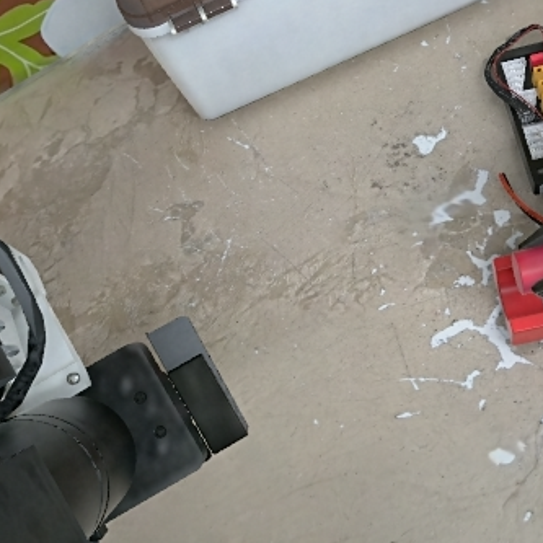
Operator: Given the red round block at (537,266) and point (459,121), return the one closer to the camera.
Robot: The red round block at (537,266)
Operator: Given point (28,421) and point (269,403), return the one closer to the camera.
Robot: Point (28,421)
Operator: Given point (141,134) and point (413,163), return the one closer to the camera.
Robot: Point (413,163)
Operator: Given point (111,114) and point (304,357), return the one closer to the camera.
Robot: Point (304,357)
